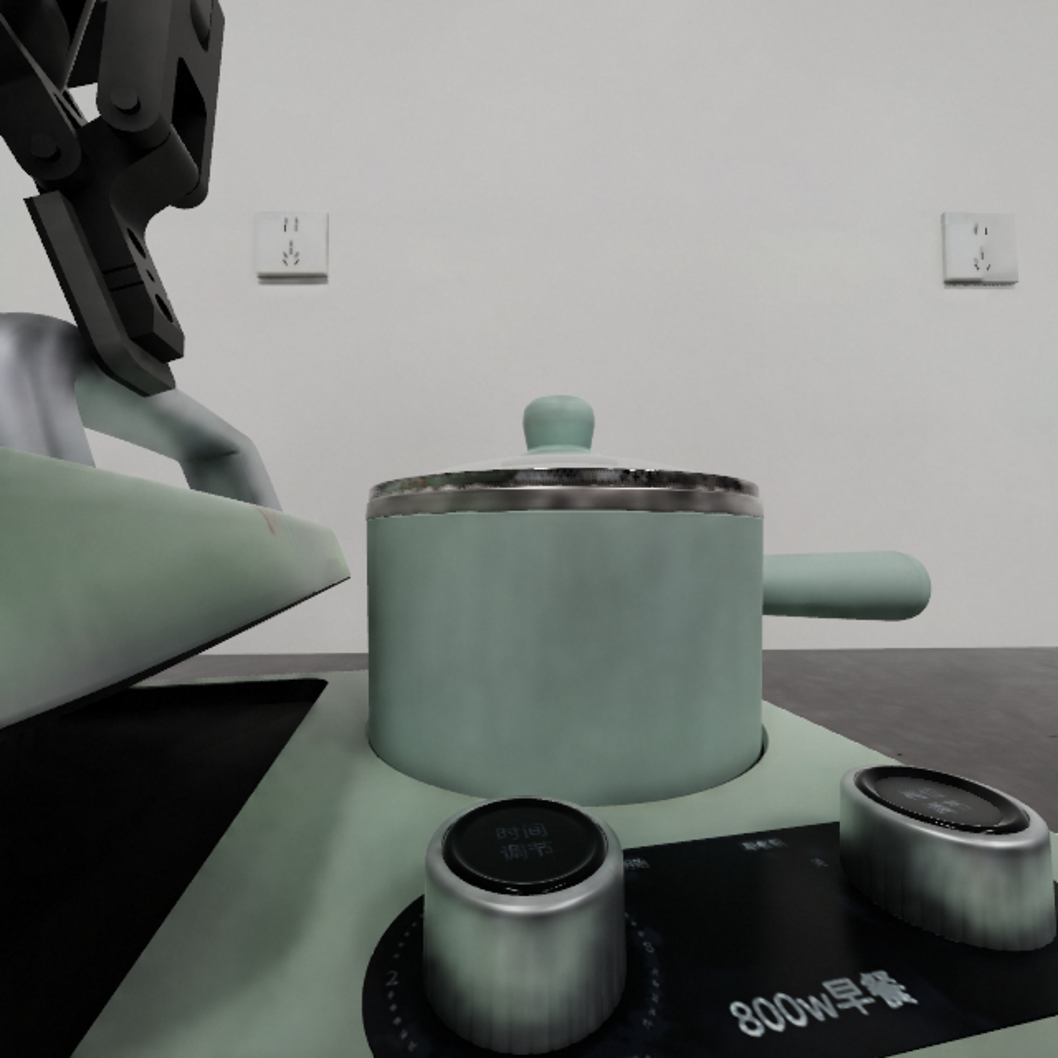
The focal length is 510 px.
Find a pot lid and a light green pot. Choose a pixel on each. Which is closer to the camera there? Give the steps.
Pot lid: at (551, 443), depth ≈ 20.6 cm
Light green pot: at (554, 605), depth ≈ 13.9 cm
Compare the depths: 13.9 < 20.6
Closer to the camera: light green pot
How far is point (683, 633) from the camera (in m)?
0.144
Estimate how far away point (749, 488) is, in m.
0.168
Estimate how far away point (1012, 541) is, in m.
0.645
